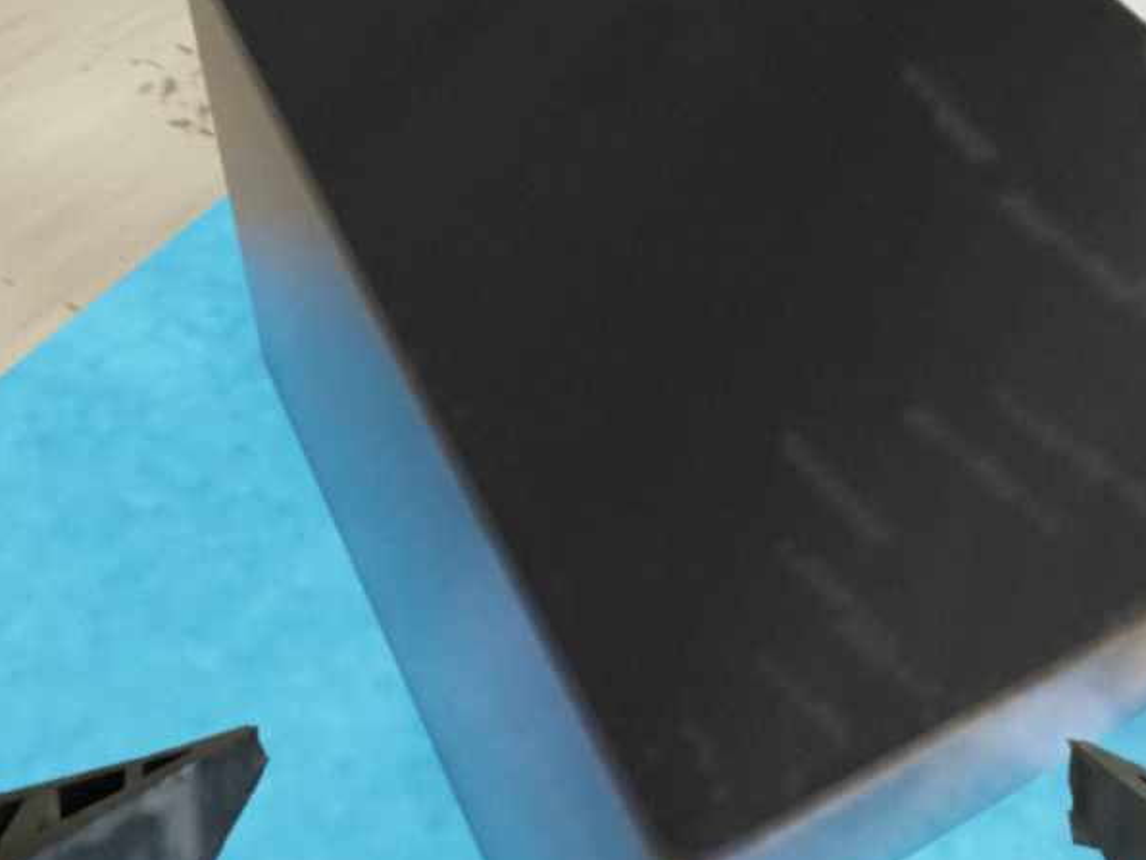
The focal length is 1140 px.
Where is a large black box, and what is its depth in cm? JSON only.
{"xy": [616, 181], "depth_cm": 17.7}
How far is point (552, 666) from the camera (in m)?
0.132
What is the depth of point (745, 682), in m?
0.130
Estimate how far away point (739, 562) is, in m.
0.139
